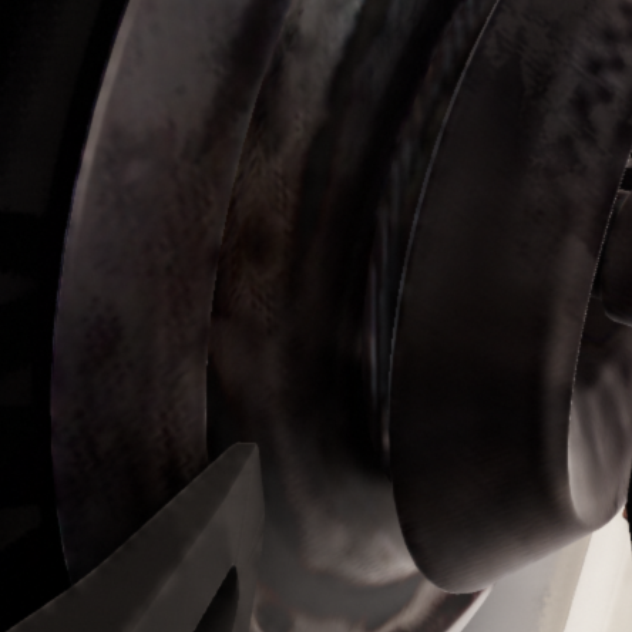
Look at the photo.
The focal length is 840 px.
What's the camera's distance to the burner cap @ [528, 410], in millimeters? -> 116
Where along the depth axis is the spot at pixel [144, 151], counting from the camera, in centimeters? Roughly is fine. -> 9
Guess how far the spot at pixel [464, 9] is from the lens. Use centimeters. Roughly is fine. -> 12
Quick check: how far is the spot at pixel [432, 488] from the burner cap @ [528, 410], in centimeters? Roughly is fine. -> 2
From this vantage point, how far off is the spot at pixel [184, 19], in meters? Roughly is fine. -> 0.09
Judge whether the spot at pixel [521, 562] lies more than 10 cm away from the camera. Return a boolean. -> True
